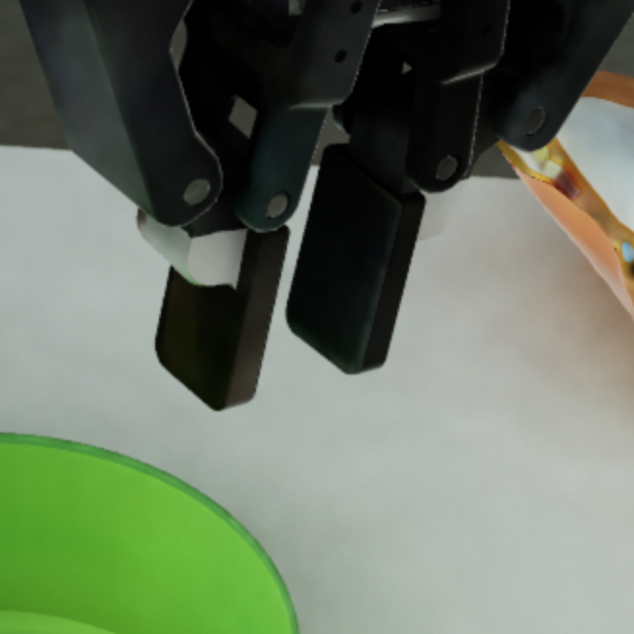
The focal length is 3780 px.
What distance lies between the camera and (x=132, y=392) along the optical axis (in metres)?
0.789

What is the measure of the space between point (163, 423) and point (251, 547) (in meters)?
0.100

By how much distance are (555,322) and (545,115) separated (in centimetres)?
15.2

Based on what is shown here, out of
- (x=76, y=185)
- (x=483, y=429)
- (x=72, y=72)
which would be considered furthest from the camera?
(x=76, y=185)

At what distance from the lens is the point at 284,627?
0.674 metres

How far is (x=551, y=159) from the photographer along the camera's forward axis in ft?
2.595

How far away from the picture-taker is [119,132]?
0.602 metres

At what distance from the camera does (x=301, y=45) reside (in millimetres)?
611

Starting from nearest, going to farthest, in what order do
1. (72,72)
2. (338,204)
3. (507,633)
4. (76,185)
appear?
1. (72,72)
2. (338,204)
3. (507,633)
4. (76,185)

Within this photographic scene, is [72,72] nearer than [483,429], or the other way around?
[72,72]

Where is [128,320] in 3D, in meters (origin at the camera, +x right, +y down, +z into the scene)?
(-0.040, 0.001, 0.808)

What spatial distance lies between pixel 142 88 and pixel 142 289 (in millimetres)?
225

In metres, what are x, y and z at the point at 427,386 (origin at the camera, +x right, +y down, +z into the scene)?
(0.023, 0.015, 0.792)

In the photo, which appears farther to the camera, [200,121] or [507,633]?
[507,633]

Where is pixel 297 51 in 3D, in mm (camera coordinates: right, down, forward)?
(-3, -43, 612)

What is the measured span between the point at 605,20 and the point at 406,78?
0.036 metres

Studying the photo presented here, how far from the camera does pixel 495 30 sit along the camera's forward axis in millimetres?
633

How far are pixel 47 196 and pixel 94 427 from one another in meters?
0.080

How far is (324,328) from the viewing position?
2.212 feet

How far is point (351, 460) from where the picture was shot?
30.43 inches

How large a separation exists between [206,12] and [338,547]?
0.520 ft

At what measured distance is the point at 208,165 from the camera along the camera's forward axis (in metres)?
0.613

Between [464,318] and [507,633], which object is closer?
[507,633]
